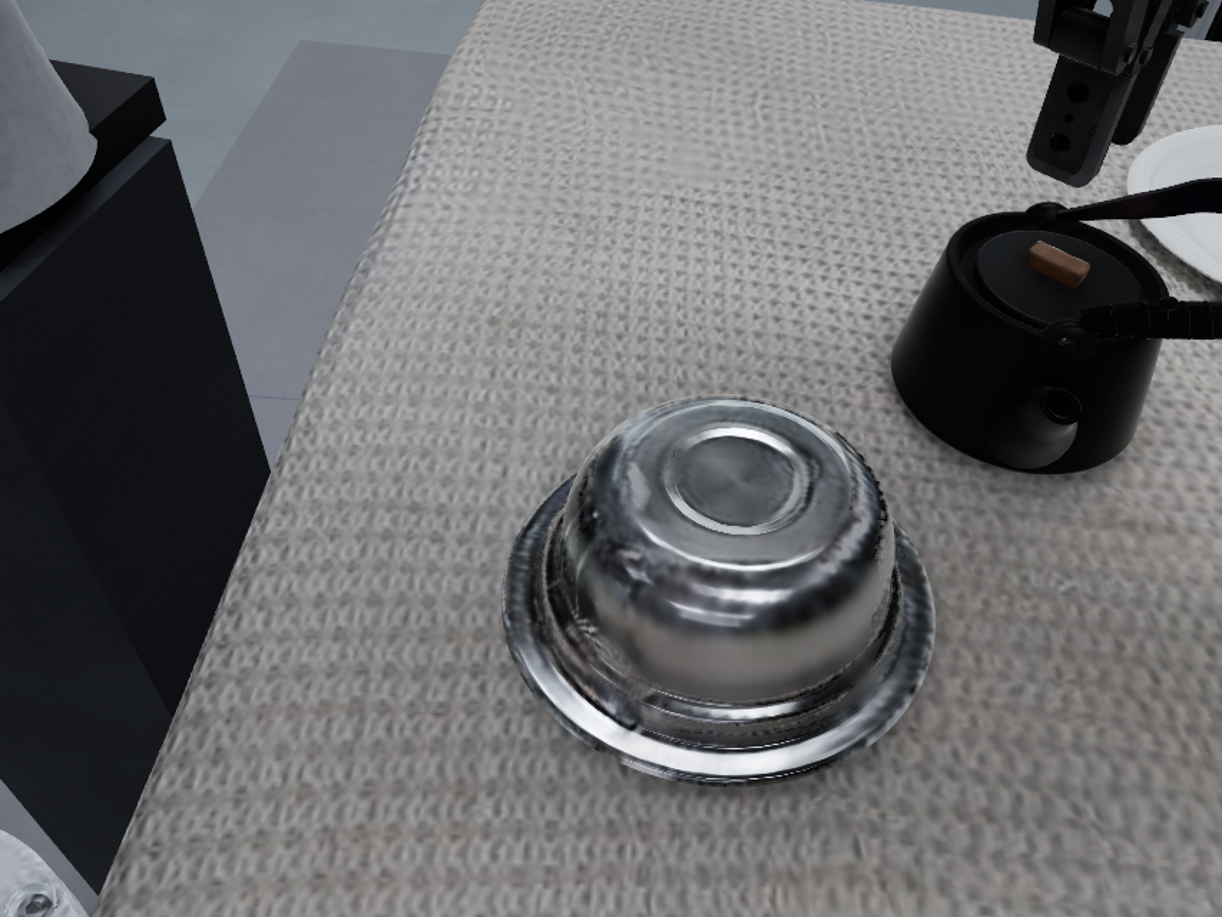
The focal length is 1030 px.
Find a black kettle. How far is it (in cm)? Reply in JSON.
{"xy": [1067, 426], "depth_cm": 32.1}
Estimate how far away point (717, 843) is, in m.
0.262
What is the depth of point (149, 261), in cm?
45.7
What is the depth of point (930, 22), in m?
0.637
